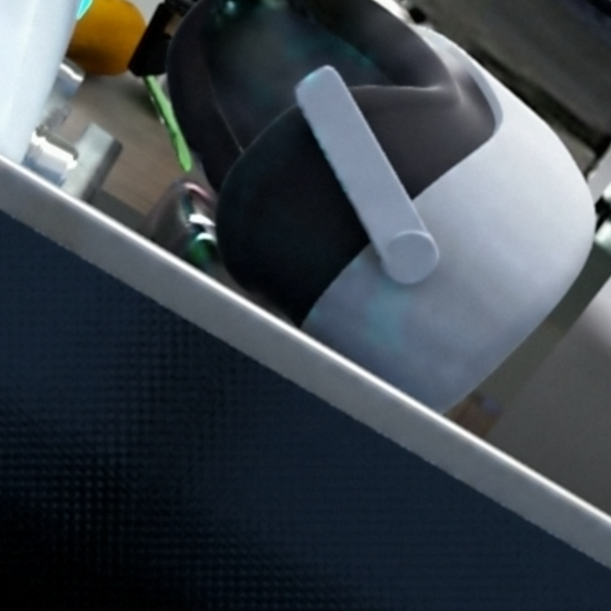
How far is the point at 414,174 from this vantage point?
1145 millimetres

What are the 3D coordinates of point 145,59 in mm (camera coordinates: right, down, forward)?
(-70, -108, 1556)

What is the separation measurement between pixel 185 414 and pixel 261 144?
531 mm

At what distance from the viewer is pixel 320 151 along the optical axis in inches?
44.59

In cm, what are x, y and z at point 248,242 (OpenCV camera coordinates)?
(-1.8, -2.1, 114.3)

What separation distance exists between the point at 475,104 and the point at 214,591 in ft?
2.025

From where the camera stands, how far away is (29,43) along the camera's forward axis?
962 millimetres

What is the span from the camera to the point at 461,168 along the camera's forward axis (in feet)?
3.761

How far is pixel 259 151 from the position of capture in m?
1.130

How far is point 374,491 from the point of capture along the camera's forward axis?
0.620m

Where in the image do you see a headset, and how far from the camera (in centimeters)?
[458,206], 114.4 centimeters

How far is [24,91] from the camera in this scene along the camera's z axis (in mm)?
957

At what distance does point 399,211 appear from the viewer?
44.66 inches

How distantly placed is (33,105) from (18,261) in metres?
0.379
